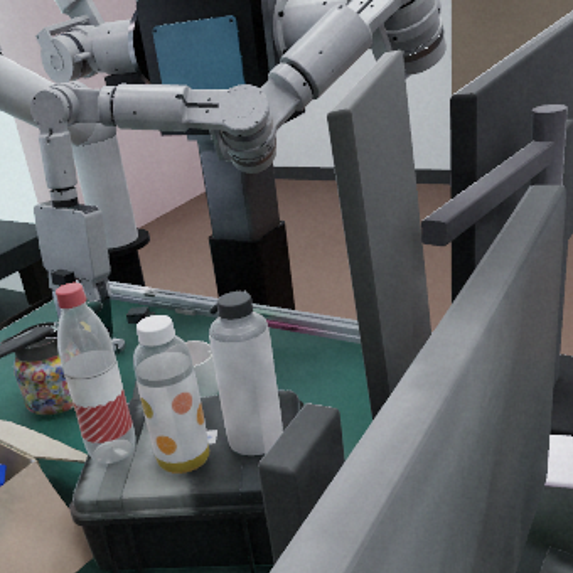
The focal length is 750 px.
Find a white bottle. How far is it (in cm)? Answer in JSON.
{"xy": [251, 341], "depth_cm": 79.1}
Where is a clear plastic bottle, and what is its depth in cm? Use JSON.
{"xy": [83, 351], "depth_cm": 82.6}
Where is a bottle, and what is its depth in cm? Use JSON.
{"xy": [187, 437], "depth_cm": 83.8}
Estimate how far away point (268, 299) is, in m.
1.778
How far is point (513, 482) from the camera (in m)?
0.591
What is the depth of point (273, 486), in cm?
49.5
